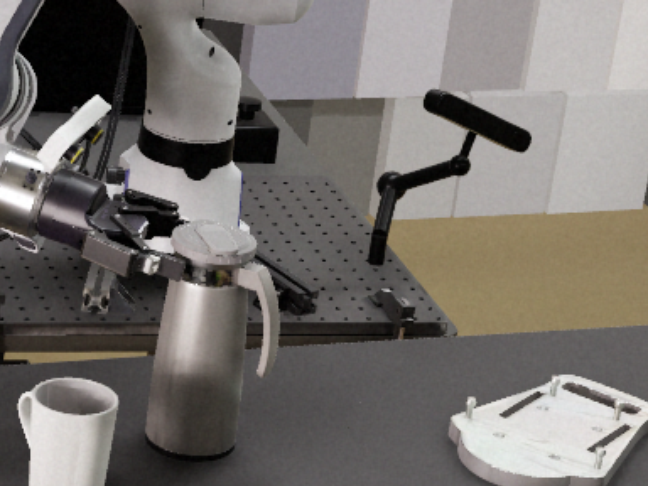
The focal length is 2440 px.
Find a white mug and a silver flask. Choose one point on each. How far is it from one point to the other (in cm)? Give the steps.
White mug: pixel (61, 468), depth: about 235.3 cm
Silver flask: pixel (215, 345), depth: about 250.0 cm
Gap across the image: about 18.4 cm
Depth gap = 250.0 - 235.3 = 14.7 cm
Distance = sqrt(gap across the image^2 + depth gap^2) = sqrt(18.4^2 + 14.7^2) = 23.6 cm
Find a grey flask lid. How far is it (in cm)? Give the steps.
Pixel: (206, 242)
Edge pixels: (172, 234), (256, 251)
Size in pixels = sqrt((256 - 172)^2 + (251 - 234)^2) = 86 px
Physical size: about 8.8 cm
Distance from the camera = focal length * physical size / size in pixels = 2440 * 8.8 / 86 = 249.7 cm
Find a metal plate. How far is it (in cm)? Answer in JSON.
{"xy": [586, 422], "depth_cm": 271.3}
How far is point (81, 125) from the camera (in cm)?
248.0
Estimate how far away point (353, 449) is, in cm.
262.3
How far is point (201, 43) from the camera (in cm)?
288.6
